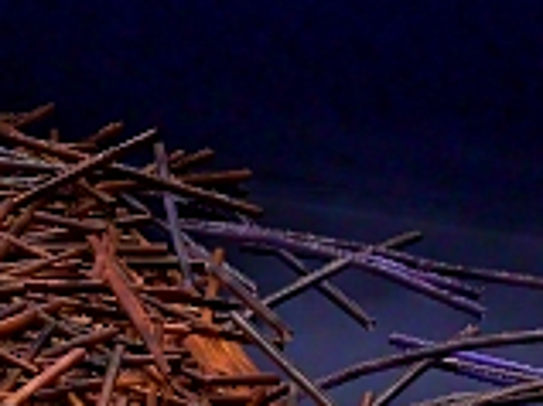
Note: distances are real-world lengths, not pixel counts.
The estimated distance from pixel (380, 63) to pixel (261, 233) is 21 mm.
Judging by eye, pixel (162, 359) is 579 mm from the camera.
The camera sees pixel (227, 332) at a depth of 602 mm.
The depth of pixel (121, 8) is 646 mm.
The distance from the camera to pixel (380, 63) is 636 mm.
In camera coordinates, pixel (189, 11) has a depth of 643 mm.
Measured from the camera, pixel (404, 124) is 637 mm away.
